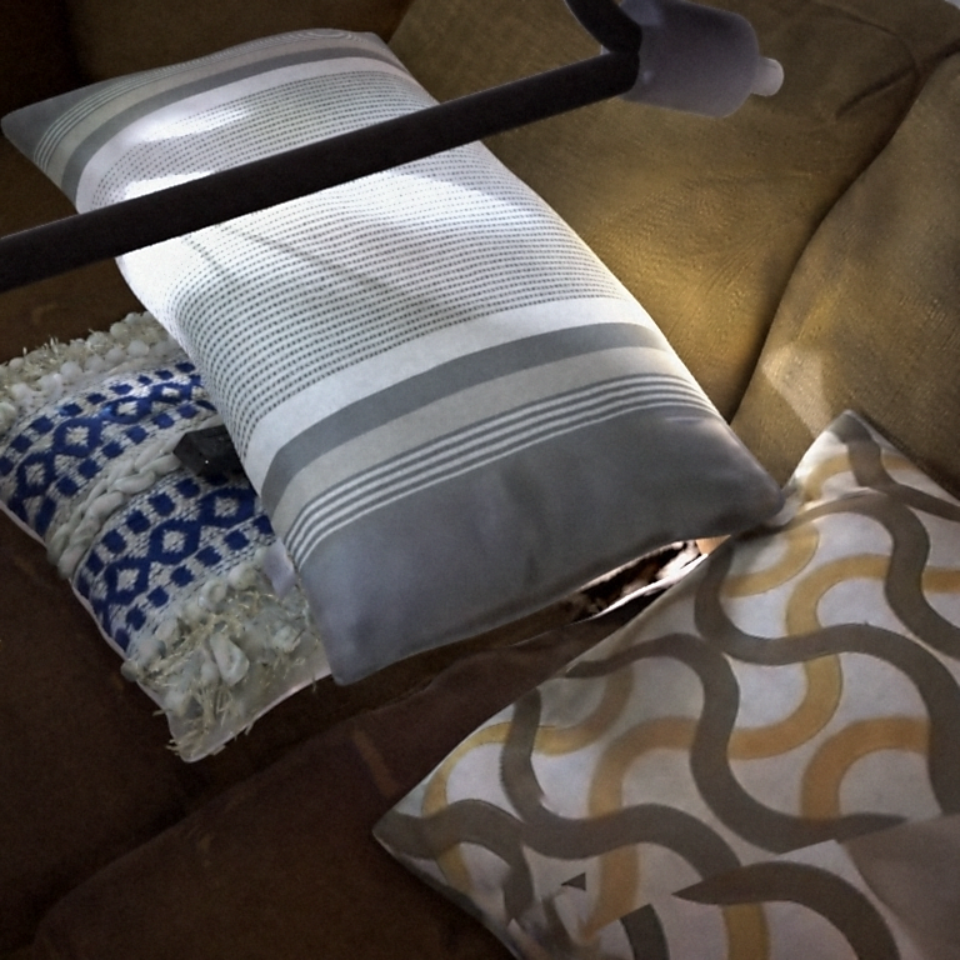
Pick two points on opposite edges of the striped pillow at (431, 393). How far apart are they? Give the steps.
True size ≈ 30.7 cm
Edge pixels: (244, 467), (643, 310)
Apparent size = √((643 − 244)² + (467 − 310)²) = 429 px
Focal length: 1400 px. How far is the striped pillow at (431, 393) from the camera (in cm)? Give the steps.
Depth = focal length × true size ÷ apparent size = 1400 × 30.7 ÷ 429 = 100.2 cm
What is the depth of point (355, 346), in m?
0.93
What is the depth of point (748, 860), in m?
0.78
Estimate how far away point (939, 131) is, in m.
1.01
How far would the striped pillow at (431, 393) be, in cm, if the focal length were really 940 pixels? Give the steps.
Depth = focal length × true size ÷ apparent size = 940 × 30.7 ÷ 429 = 67.3 cm
